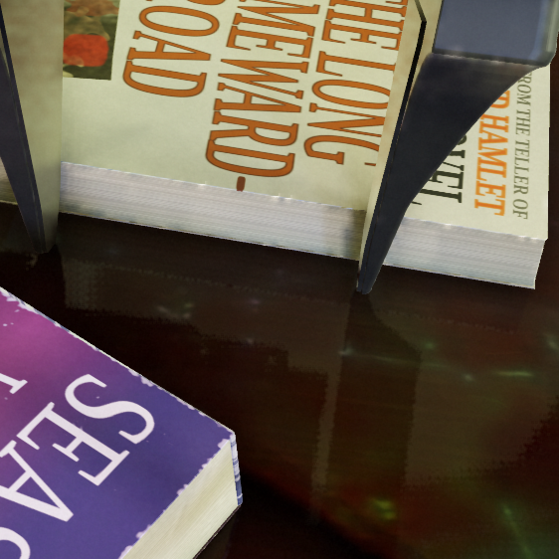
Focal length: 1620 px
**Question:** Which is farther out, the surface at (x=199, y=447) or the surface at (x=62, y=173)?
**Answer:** The surface at (x=62, y=173).

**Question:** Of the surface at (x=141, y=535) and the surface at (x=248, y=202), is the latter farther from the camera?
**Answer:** Yes.

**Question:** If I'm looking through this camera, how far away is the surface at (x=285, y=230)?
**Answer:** 15.3 in.

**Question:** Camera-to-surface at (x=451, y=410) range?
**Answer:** 14.3 in.

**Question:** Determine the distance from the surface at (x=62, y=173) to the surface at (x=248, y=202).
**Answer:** 1.8 in.

